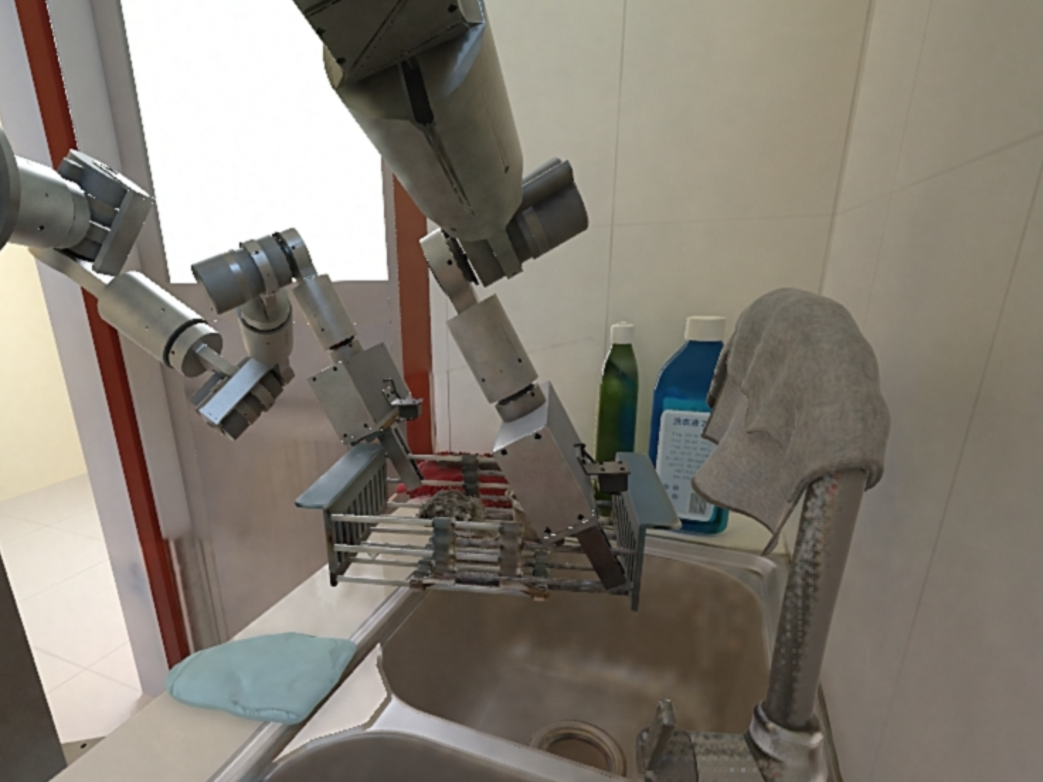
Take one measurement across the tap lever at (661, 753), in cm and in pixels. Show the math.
Real size ≈ 3.4 cm
Opposite edges: (636, 753), (692, 753)
Size in the image = 692 − 636 = 56 px
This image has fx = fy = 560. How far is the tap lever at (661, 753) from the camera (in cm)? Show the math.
Depth = focal length × real size ÷ size in the image = 560 × 3.4 ÷ 56 = 34.0 cm
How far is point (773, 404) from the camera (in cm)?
29.7
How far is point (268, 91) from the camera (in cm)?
101.9
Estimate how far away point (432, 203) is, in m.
0.306
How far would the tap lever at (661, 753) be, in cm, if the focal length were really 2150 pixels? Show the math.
Depth = focal length × real size ÷ size in the image = 2150 × 3.4 ÷ 56 = 130.5 cm
